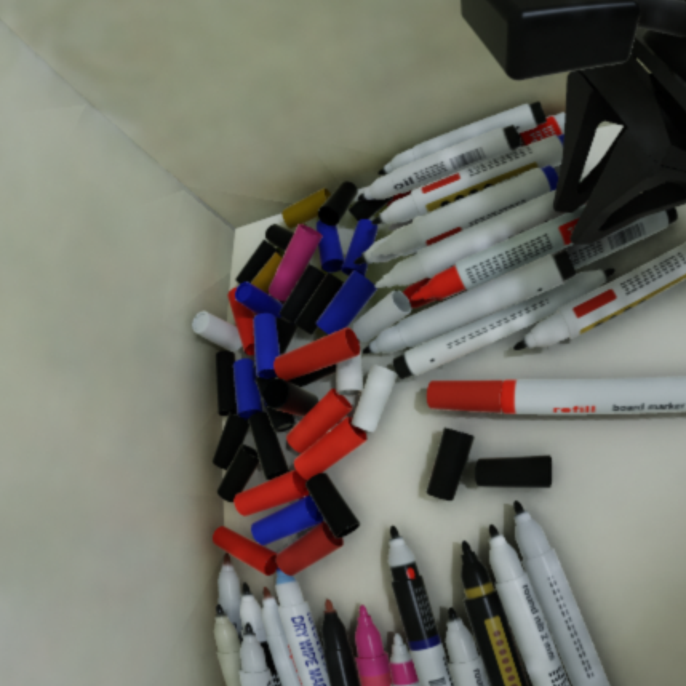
The depth of the spot at column 514, row 618 is 194 mm.
The distance from the white marker at column 630, row 397 to the spot at column 424, row 365 is 110 mm.
As the crow flies, the spot at column 275, row 250 to the spot at column 598, row 213 is 220 mm.
Measured from the camera, the white marker at column 630, row 397 is 197 mm away.
The distance of the spot at column 514, row 618 from the spot at column 512, row 331 is about 149 mm.
The spot at column 275, row 250 appears at a camera distance of 332 mm.
From the viewpoint of this photo, the spot at column 512, row 331 is 243 mm away.
Looking through the camera, the spot at column 424, row 365 is about 256 mm away.
